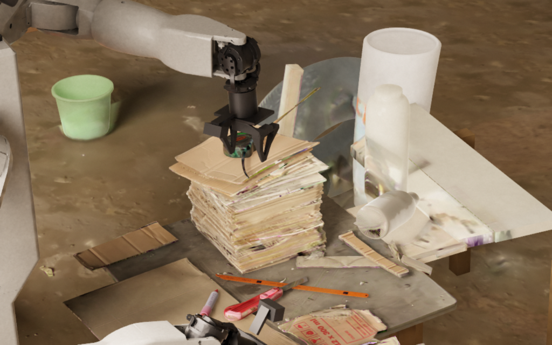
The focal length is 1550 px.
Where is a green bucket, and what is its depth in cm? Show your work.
Position in the image: (92, 110)
Endpoints: (57, 107), (110, 107)
Span in pixels = 110 - 57 = 53 px
True span ≈ 15.9 cm
Distance = focal length · true span / span in pixels = 1550 · 15.9 / 53 = 465.0 cm
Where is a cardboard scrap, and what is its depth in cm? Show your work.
Position in the image: (359, 262)
Endpoints: (296, 258), (367, 258)
Span in pixels = 367 - 296 = 71 px
True span ≈ 14.8 cm
Distance = focal length · true span / span in pixels = 1550 · 14.8 / 71 = 323.1 cm
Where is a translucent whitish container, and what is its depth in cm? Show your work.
Position in the image: (378, 181)
Endpoints: (365, 143), (409, 144)
Span in pixels = √((409 - 365)² + (144 - 143)²) = 44 px
True span ≈ 9.5 cm
Distance = focal length · true span / span in pixels = 1550 · 9.5 / 44 = 334.7 cm
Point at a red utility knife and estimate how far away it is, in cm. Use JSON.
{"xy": [246, 311], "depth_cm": 305.7}
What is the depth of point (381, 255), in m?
3.237
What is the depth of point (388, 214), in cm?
326.4
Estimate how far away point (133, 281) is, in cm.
318.6
